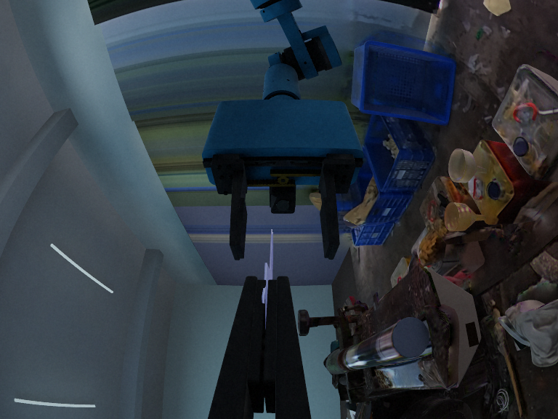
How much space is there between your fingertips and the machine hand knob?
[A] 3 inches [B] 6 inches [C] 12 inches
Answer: C
